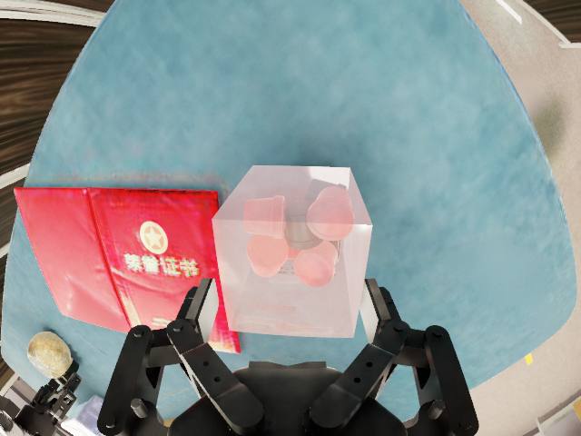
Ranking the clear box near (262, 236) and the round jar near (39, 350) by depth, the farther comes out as the round jar.
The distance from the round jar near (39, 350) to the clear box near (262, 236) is 537 millimeters.
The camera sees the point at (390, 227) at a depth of 261 millimeters.
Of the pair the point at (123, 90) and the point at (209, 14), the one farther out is the point at (123, 90).
